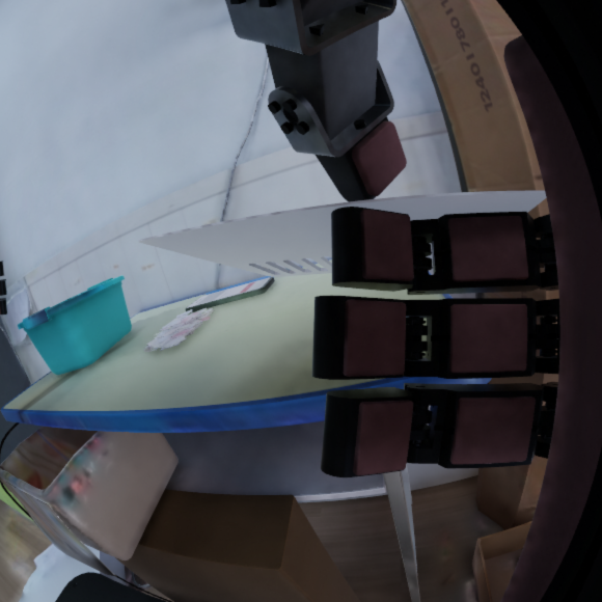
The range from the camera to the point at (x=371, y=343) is 0.094m.
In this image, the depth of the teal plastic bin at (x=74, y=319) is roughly 0.383m.
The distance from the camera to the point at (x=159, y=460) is 0.346m.
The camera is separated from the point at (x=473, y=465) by 0.088m.
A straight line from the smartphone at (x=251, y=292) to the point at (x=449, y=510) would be 0.806m long.
